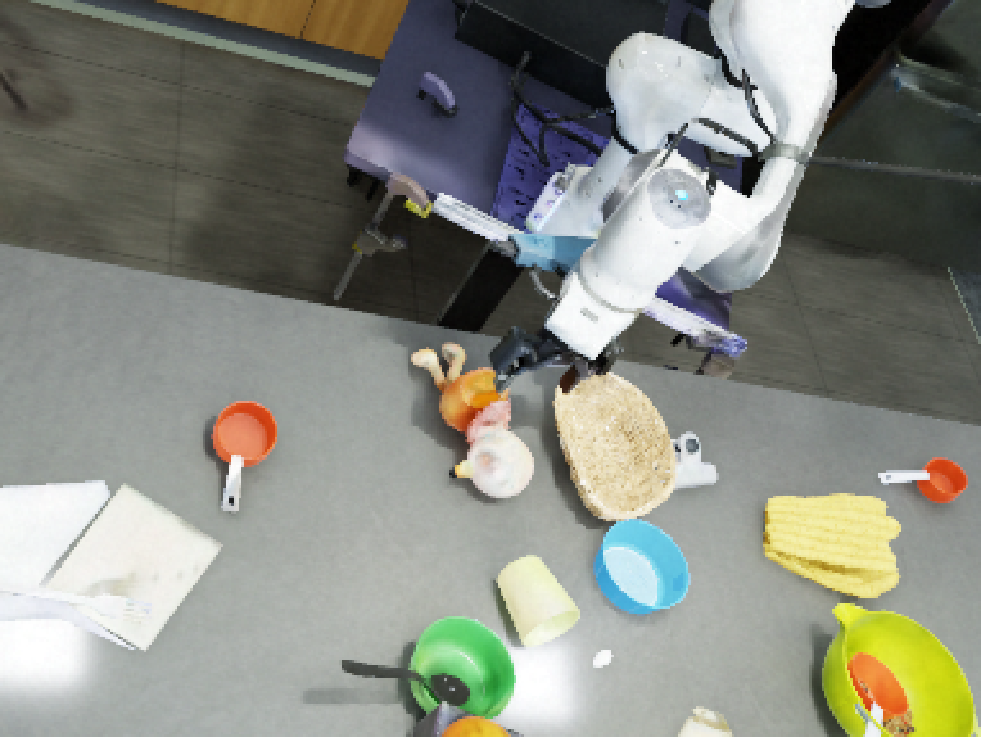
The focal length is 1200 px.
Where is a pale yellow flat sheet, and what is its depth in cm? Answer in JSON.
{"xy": [124, 545], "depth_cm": 128.8}
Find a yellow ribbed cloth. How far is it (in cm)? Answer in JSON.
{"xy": [825, 548], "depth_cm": 160.1}
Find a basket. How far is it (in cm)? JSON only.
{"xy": [648, 496], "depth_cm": 155.0}
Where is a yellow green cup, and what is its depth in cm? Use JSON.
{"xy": [520, 581], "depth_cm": 138.0}
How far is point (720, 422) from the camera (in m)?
1.728
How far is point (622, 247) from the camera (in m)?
1.208
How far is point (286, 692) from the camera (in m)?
1.260
